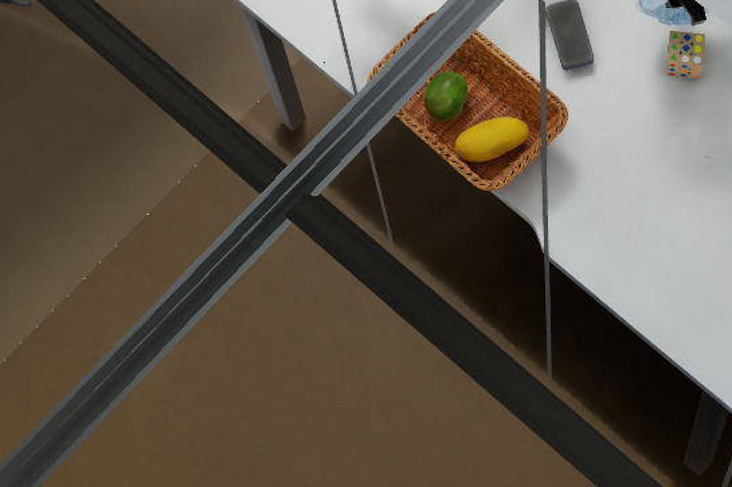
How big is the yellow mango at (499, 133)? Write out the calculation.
Physical span ≈ 11.3 cm
Edges: (459, 154), (523, 122)
Span in pixels = √((523 − 459)² + (154 − 122)²) = 72 px
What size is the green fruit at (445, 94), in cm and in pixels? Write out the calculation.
Physical span ≈ 7.6 cm
Edges: (445, 72), (445, 120)
Span in pixels = 120 − 72 = 48 px
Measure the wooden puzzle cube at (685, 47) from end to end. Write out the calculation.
Physical span ≈ 7.5 cm
Edges: (683, 77), (687, 32)
Span in pixels = √((687 − 683)² + (77 − 32)²) = 45 px
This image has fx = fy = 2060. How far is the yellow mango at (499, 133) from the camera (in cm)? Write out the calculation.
Depth = focal length × physical span / span in pixels = 2060 × 11.3 / 72 = 323.3 cm
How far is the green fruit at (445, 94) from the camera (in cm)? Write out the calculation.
Depth = focal length × physical span / span in pixels = 2060 × 7.6 / 48 = 326.2 cm
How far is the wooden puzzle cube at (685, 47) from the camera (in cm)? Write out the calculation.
Depth = focal length × physical span / span in pixels = 2060 × 7.5 / 45 = 343.3 cm
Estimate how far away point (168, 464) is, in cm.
388.2
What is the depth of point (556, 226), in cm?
322.7
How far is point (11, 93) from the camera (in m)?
4.203
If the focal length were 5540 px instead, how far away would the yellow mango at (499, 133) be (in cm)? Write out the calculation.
Depth = focal length × physical span / span in pixels = 5540 × 11.3 / 72 = 869.5 cm
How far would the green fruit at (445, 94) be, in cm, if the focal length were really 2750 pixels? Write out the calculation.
Depth = focal length × physical span / span in pixels = 2750 × 7.6 / 48 = 435.4 cm
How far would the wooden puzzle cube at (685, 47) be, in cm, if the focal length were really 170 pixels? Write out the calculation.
Depth = focal length × physical span / span in pixels = 170 × 7.5 / 45 = 28.3 cm
